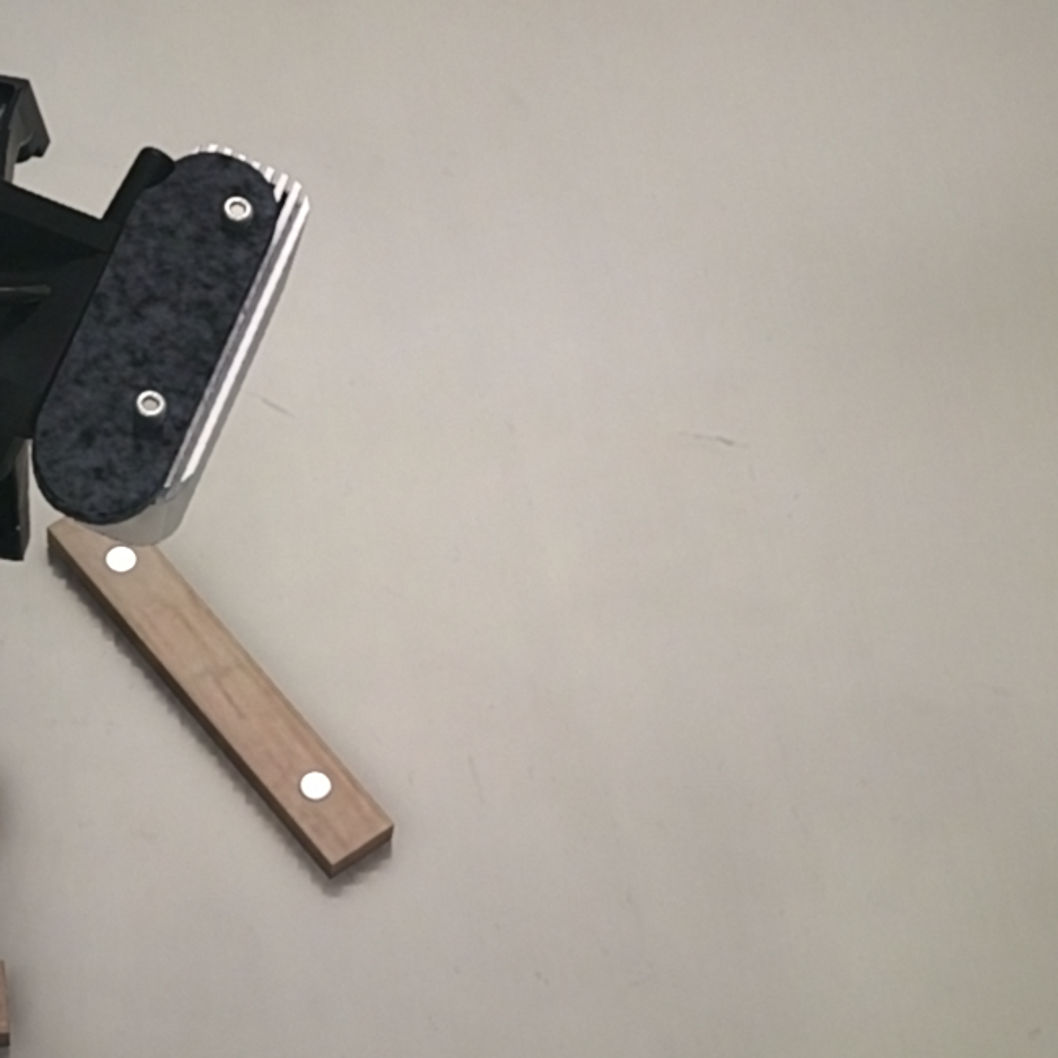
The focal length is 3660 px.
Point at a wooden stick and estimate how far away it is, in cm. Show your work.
Location: (324, 819)
Edges: (187, 710), (250, 656)
Size in the image = √((250 - 187)² + (710 - 656)²) = 83 px
True size ≈ 1.9 cm
Distance = focal length × true size / size in the image = 3660 × 1.9 / 83 = 83.8 cm
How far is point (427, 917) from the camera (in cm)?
81.0
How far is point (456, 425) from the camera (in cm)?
88.2
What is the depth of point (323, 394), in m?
0.885
